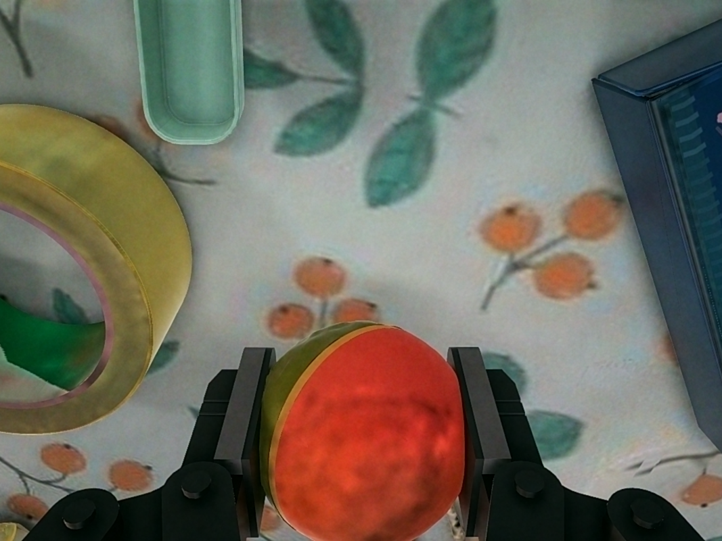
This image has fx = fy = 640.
Not the pixel distance, the real one: how far is pixel (75, 138) from the yellow tape roll @ (79, 198)? Give it in inches. -> About 1.2 in.
how far away is pixel (353, 400) from the camera in this shot
Give it in inches. -> About 4.7 in.
If I'm looking through this camera, how far away is pixel (591, 527)? Give it in inches. -> About 4.3 in.
Which is the more faraway one, the yellow tape roll @ (79, 198) or pixel (688, 538)? -> The yellow tape roll @ (79, 198).
What depth would a depth sensor at the camera report for pixel (300, 2)? Give it in inches. -> About 7.7 in.
I want to know how far pixel (591, 527) is from pixel (589, 149). Give it in inches. -> About 5.5 in.
